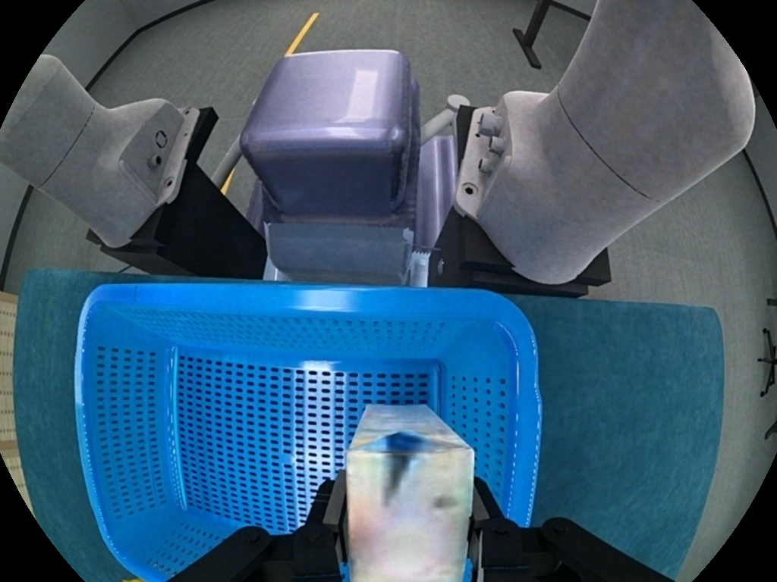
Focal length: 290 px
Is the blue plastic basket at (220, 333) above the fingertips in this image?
yes
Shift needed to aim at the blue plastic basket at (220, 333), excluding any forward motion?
13.1 centimetres to the left / 5.5 centimetres up
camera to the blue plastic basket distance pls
18.9 centimetres
